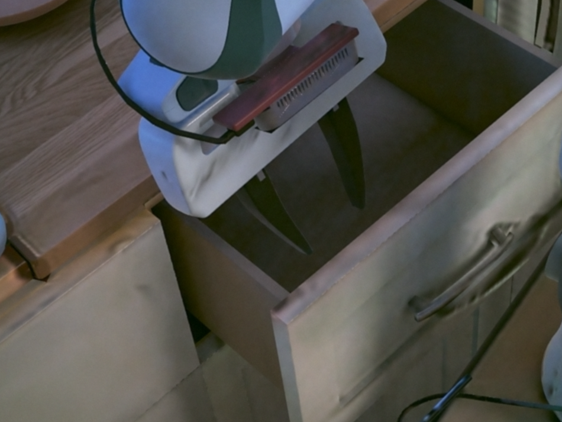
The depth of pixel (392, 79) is 125 cm.
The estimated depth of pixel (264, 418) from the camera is 125 cm.
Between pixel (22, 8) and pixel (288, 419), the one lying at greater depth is pixel (288, 419).
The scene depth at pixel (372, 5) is 101 cm.
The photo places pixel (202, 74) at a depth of 64 cm.
